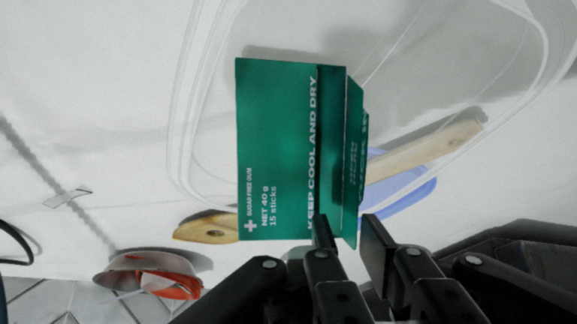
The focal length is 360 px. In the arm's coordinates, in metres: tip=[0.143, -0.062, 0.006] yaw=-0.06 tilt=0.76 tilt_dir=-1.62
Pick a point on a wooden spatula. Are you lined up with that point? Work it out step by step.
Wooden spatula: pixel (225, 220)
Where the gripper would land if lowered straight down: (334, 161)
Offset right in the image ≈ -0.077 m
Offset up in the image ≈ -0.149 m
Image right, in the arm's axes = (cos(yaw), sin(yaw)) = (cos(-0.06), sin(-0.06)) = (0.998, -0.060)
Image up, in the arm's axes = (-sin(yaw), cos(yaw)) = (0.060, 0.998)
Move = offset right * image right + offset up * image up = -0.077 * (0.998, -0.060) + (-0.149) * (0.060, 0.998) = (-0.086, -0.144) m
Goal = tip + move = (0.143, -0.062) + (-0.086, -0.144) = (0.057, -0.206) m
Distance to move = sqrt((-0.086)^2 + (-0.144)^2) = 0.168 m
Lined up (within 0.02 m)? 0.168 >= 0.02, so no
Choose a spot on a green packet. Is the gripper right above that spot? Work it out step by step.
Green packet: pixel (302, 119)
Where the gripper would land if lowered straight down: (334, 161)
Offset right in the image ≈ -0.018 m
Offset up in the image ≈ 0.020 m
Image right, in the arm's axes = (cos(yaw), sin(yaw)) = (cos(-0.06), sin(-0.06)) = (0.998, -0.060)
Image up, in the arm's axes = (-sin(yaw), cos(yaw)) = (0.060, 0.998)
Move = offset right * image right + offset up * image up = -0.018 * (0.998, -0.060) + 0.020 * (0.060, 0.998) = (-0.017, 0.021) m
Goal = tip + move = (0.143, -0.062) + (-0.017, 0.021) = (0.126, -0.041) m
Distance to move = sqrt((-0.017)^2 + 0.021^2) = 0.027 m
Lined up (within 0.02 m)? 0.027 >= 0.02, so no
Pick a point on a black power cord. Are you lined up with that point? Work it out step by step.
Black power cord: pixel (5, 226)
Where the gripper would land if lowered straight down: (334, 161)
Offset right in the image ≈ -0.300 m
Offset up in the image ≈ -0.183 m
Image right, in the arm's axes = (cos(yaw), sin(yaw)) = (cos(-0.06), sin(-0.06)) = (0.998, -0.060)
Image up, in the arm's axes = (-sin(yaw), cos(yaw)) = (0.060, 0.998)
Move = offset right * image right + offset up * image up = -0.300 * (0.998, -0.060) + (-0.183) * (0.060, 0.998) = (-0.310, -0.165) m
Goal = tip + move = (0.143, -0.062) + (-0.310, -0.165) = (-0.167, -0.227) m
Distance to move = sqrt((-0.310)^2 + (-0.165)^2) = 0.351 m
Lined up (within 0.02 m)? 0.351 >= 0.02, so no
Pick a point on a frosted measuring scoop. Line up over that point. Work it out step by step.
Frosted measuring scoop: pixel (149, 280)
Where the gripper would land if lowered straight down: (334, 161)
Offset right in the image ≈ -0.191 m
Offset up in the image ≈ -0.305 m
Image right, in the arm's axes = (cos(yaw), sin(yaw)) = (cos(-0.06), sin(-0.06)) = (0.998, -0.060)
Image up, in the arm's axes = (-sin(yaw), cos(yaw)) = (0.060, 0.998)
Move = offset right * image right + offset up * image up = -0.191 * (0.998, -0.060) + (-0.305) * (0.060, 0.998) = (-0.209, -0.293) m
Goal = tip + move = (0.143, -0.062) + (-0.209, -0.293) = (-0.066, -0.355) m
Distance to move = sqrt((-0.209)^2 + (-0.293)^2) = 0.360 m
Lined up already (within 0.02 m)? 0.360 >= 0.02, so no
